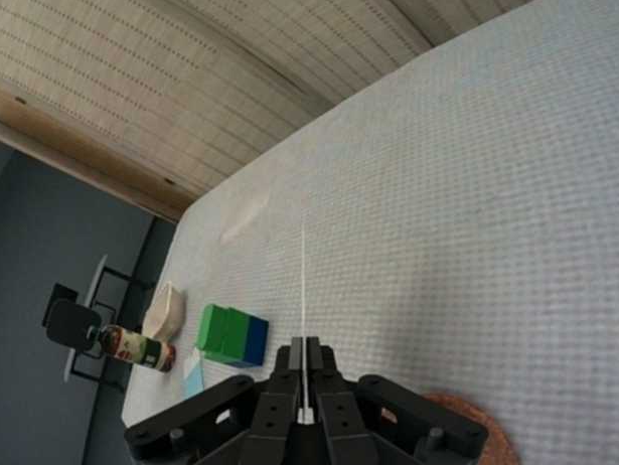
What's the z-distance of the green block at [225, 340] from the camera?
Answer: 41.1 cm
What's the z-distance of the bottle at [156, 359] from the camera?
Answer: 64.4 cm
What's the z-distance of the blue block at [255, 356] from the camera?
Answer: 43.0 cm
